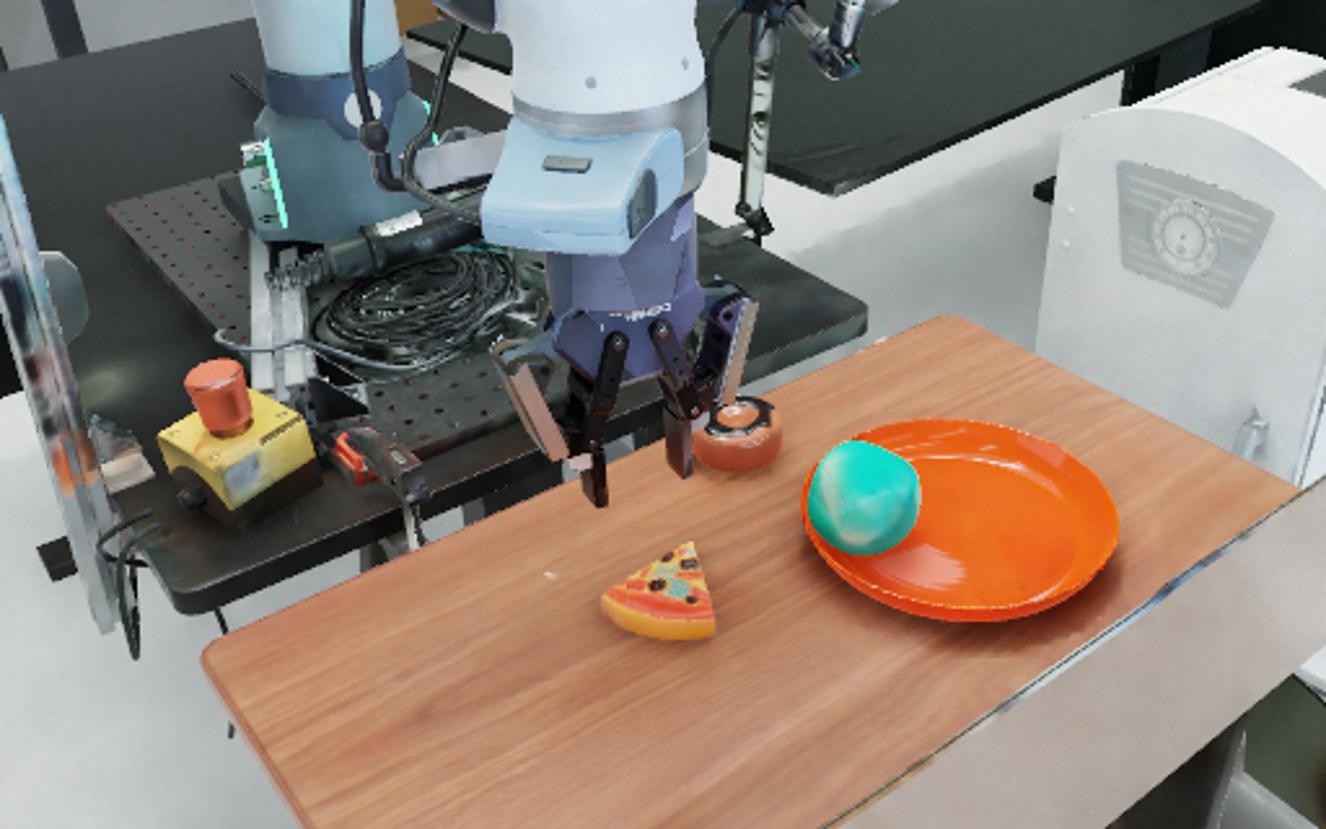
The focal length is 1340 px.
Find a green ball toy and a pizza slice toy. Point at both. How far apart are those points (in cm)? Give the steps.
Green ball toy: at (876, 480), depth: about 74.9 cm
Pizza slice toy: at (677, 589), depth: about 74.1 cm
Difference in the image plane: about 12.7 cm
Depth difference = 74.9 - 74.1 = 0.8 cm
Total distance = sqrt(difference in the image plane^2 + depth difference^2) = sqrt(12.7^2 + 0.8^2) = 12.7 cm
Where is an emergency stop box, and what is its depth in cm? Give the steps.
Position in the image: (255, 439)
Opposite edges: (190, 373), (272, 512)
Span in the image = sqrt((272 - 190)^2 + (512 - 373)^2) = 161 px
True span: about 11.0 cm
Distance = focal length * true span / span in the image = 1340 * 11.0 / 161 = 91.6 cm
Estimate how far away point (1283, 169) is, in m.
0.946
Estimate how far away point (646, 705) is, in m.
0.692
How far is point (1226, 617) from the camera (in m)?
0.591
